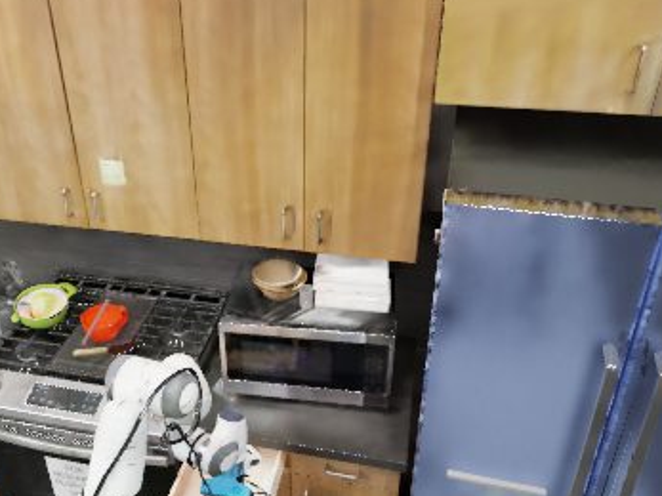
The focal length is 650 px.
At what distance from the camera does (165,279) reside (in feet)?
8.318

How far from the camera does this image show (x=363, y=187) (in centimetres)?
187.8

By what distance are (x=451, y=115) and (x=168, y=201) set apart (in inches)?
35.97

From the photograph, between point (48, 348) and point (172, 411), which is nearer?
point (172, 411)

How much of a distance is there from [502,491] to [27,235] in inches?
77.72

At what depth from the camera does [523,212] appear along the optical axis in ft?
4.321

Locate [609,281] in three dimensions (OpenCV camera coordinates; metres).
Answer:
(0.543, 0.065, 1.353)

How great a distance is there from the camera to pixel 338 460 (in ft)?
6.576

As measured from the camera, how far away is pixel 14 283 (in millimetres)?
2680

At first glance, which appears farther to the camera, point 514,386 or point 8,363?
point 8,363

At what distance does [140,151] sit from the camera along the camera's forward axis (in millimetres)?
1935

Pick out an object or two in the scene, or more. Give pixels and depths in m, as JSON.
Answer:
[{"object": "microwave", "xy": [315, 365], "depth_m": 2.056}]

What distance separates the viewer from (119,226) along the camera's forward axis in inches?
82.08

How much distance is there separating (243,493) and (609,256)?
1.073 m

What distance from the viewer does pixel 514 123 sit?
1.832 m

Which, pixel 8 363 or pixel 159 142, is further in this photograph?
pixel 8 363

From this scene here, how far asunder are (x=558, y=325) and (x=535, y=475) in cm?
44.0

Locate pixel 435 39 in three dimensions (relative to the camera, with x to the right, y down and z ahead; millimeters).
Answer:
(255, -518, 1646)
